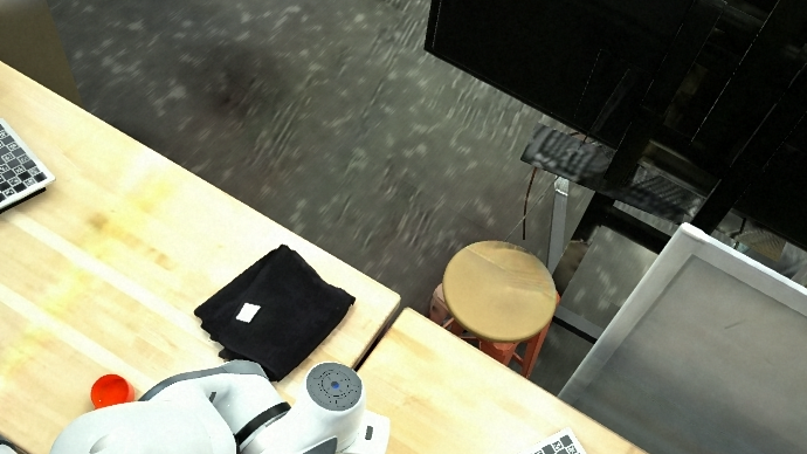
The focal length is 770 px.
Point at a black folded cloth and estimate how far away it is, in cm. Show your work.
Position in the image: (277, 315)
Endpoints: (222, 358), (318, 273)
Size in pixels = sqrt((318 - 222)^2 + (358 - 273)^2) = 128 px
Real size ≈ 23.3 cm
Distance = focal length * real size / size in pixels = 770 * 23.3 / 128 = 140.2 cm
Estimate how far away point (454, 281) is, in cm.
182.1
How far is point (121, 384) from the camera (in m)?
1.310
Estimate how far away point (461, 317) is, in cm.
177.6
